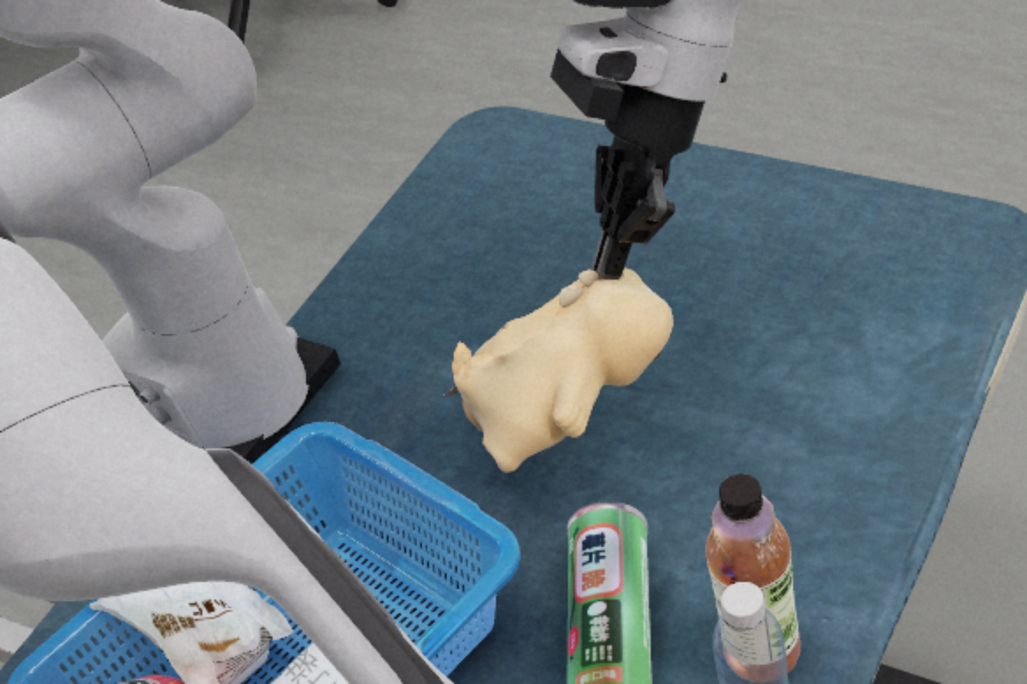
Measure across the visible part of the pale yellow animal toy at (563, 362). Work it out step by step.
True size: about 19.8 cm
Edges: (468, 417), (667, 304)
Size in the image = sqrt((667 - 468)^2 + (417 - 304)^2) = 229 px
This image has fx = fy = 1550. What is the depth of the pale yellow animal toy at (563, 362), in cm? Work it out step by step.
Distance = focal length * true size / size in the image = 1550 * 19.8 / 229 = 134.0 cm
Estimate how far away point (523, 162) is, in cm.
174.3
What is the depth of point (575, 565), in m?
1.274
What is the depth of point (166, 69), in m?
1.219
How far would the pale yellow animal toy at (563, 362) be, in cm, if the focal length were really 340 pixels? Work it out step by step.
Distance = focal length * true size / size in the image = 340 * 19.8 / 229 = 29.4 cm
